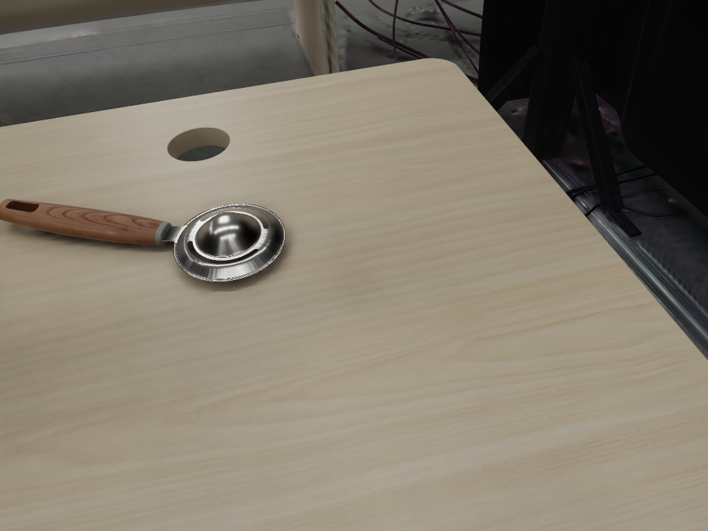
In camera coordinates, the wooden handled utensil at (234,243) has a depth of 37.8 centimetres.
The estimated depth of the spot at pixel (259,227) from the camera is 39.5 centimetres.
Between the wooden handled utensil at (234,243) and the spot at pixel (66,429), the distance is 14.0 centimetres.
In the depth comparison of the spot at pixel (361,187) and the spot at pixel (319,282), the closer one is the spot at pixel (319,282).
